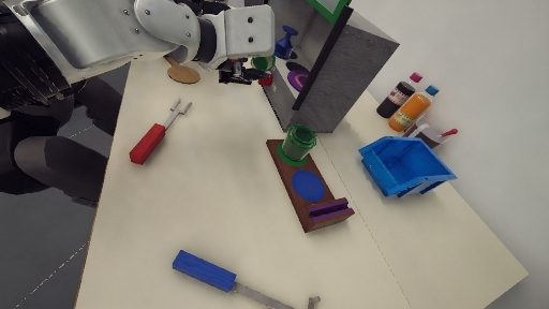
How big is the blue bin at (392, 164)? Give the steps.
Real span ≈ 16.1 cm
Edge pixels: (392, 136), (421, 194)
Apparent span = √((421 - 392)² + (194 - 136)²) = 65 px
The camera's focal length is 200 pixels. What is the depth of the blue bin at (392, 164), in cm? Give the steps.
Distance from the camera = focal length · real span / apparent span = 200 · 16.1 / 65 = 49.5 cm
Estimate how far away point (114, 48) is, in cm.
16.6
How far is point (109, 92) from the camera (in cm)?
54.4
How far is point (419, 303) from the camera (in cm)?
31.4
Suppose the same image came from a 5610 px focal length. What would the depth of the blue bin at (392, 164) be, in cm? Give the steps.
Distance from the camera = focal length · real span / apparent span = 5610 · 16.1 / 65 = 1389.6 cm
